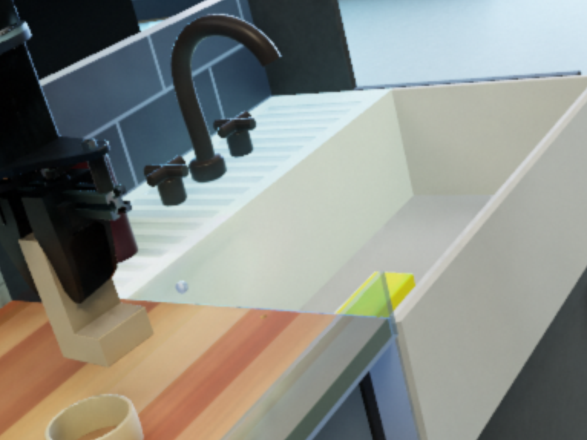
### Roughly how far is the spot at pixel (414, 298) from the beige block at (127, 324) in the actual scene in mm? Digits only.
143

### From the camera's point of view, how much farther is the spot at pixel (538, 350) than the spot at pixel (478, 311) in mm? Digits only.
126

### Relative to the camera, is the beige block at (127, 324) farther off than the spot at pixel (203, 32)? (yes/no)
No.

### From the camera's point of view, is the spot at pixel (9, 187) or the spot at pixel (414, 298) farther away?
spot at pixel (414, 298)

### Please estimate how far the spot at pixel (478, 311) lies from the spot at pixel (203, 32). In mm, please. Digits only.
259

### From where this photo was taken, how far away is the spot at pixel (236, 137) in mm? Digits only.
748

